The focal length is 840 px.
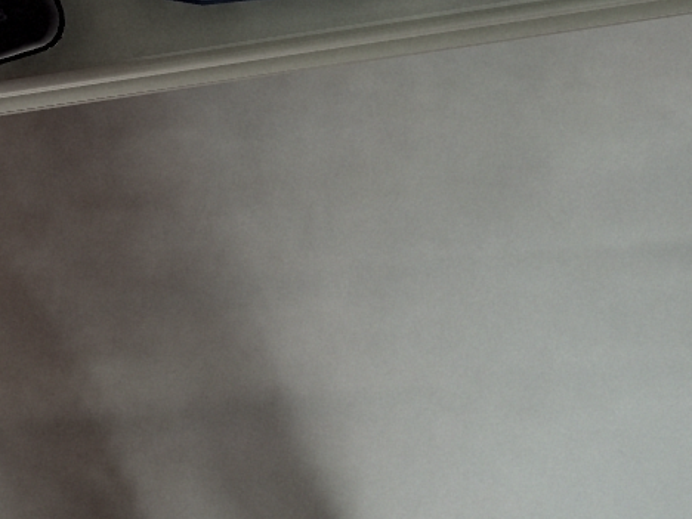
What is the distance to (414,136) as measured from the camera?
0.251 ft

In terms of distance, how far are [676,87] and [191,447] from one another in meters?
0.057

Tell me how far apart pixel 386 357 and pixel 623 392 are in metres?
0.024

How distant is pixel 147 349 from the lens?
8.1 centimetres

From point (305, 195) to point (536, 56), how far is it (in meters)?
0.023

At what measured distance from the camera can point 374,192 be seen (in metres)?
0.078

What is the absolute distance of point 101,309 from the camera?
79mm

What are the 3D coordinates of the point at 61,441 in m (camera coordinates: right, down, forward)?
(-0.029, 0.019, 0.083)

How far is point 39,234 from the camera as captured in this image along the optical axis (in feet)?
0.248

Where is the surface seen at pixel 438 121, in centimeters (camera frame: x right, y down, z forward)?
(0.8, -1.2, 7.6)

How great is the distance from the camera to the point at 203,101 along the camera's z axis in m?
0.073

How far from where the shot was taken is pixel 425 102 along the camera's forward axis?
7.5 centimetres

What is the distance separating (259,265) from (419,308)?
0.052 feet

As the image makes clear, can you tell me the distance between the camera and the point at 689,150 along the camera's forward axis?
80 mm

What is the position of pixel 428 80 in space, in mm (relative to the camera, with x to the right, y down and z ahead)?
(7, -16, 75)

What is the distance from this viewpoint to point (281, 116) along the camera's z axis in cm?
7.4
